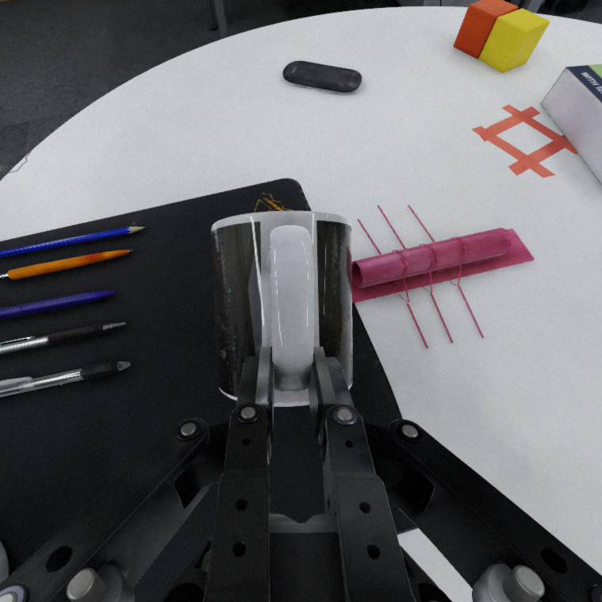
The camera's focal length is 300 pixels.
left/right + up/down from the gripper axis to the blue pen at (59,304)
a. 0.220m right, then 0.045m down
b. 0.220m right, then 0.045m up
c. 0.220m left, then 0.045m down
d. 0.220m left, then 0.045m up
c.
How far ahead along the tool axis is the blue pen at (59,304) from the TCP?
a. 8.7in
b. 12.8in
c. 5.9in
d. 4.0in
c.
